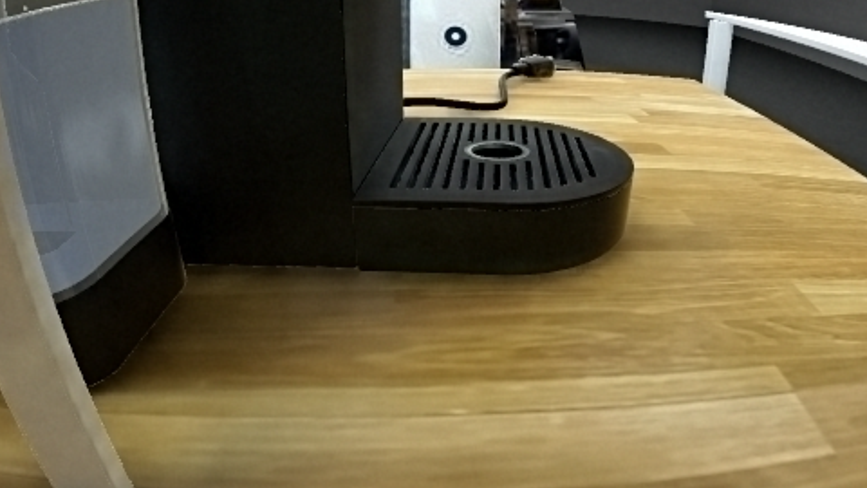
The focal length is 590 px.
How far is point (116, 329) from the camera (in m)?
0.158
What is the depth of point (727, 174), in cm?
33.5
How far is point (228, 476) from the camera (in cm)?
13.2
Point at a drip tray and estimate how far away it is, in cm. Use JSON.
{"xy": [537, 217], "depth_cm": 20.5}
